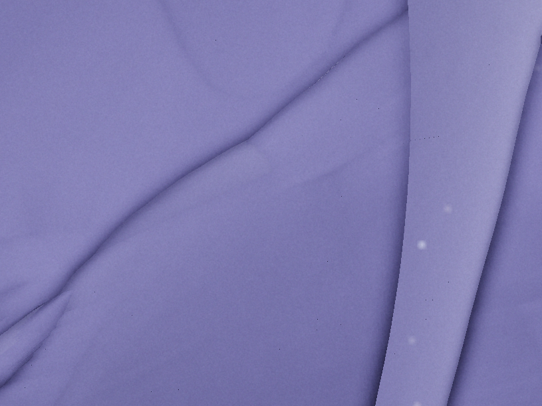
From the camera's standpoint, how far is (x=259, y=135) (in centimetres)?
4.6

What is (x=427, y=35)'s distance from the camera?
18 mm

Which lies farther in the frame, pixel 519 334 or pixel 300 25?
pixel 300 25

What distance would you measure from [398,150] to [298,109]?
0.041 ft

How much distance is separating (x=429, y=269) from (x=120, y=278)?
0.088 ft

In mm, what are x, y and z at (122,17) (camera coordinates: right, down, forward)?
(-11, -14, 40)

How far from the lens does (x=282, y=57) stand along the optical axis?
45 millimetres

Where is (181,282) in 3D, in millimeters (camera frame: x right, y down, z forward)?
(-6, 5, 36)

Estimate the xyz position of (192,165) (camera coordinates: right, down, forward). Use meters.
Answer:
(-0.007, -0.003, 0.046)

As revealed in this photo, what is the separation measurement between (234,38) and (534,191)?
0.03 meters

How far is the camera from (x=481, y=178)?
0.079ft

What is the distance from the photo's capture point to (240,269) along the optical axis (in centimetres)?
3.4

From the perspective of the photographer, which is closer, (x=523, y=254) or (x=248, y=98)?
(x=523, y=254)

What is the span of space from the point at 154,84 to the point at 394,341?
3.3cm

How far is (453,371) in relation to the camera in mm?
22

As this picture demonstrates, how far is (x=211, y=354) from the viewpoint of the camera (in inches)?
1.17

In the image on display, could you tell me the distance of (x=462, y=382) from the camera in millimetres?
22

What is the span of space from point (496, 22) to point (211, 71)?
2.5 cm

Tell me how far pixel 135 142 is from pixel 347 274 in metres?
0.02

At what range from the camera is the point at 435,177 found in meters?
0.02
